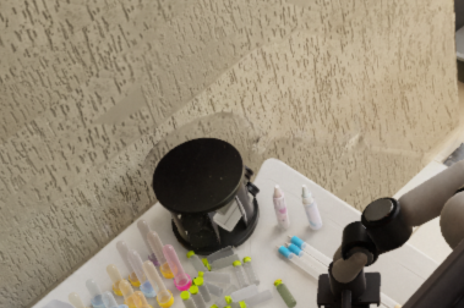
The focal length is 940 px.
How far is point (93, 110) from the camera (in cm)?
178.5
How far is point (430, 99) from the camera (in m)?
2.640
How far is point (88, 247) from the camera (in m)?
1.971
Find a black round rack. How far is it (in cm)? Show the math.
Location: (206, 172)
Edges: (182, 143), (233, 249)
Span in the image = sqrt((233 - 182)^2 + (249 - 143)^2) = 118 px
Actual span: about 23.5 cm
Depth = focal length * actual span / span in the image = 940 * 23.5 / 118 = 187.2 cm
